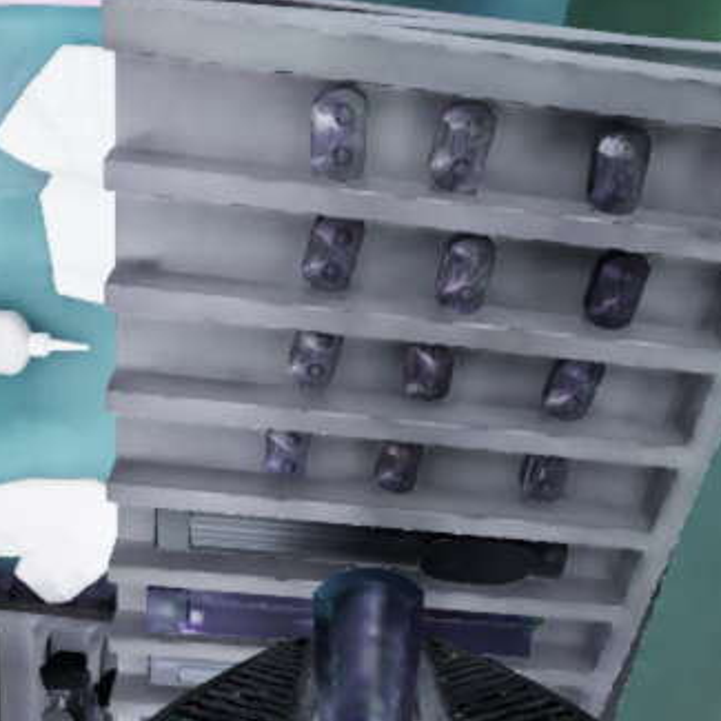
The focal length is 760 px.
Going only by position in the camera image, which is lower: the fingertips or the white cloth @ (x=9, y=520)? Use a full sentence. In the camera image, the fingertips appear lower than the white cloth @ (x=9, y=520).
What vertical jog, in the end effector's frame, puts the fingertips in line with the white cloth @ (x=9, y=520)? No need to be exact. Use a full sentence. The up/down move of the end effector in its own frame that lines it up with the white cloth @ (x=9, y=520) is 9 cm down.
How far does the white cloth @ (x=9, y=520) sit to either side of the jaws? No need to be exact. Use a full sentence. To be in line with the white cloth @ (x=9, y=520), the fingertips should slide 21 cm to the left.
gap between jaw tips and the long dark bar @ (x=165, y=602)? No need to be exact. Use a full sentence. The long dark bar @ (x=165, y=602) is located 10 cm from the end effector's fingertips.
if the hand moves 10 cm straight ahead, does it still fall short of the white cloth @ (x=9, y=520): yes
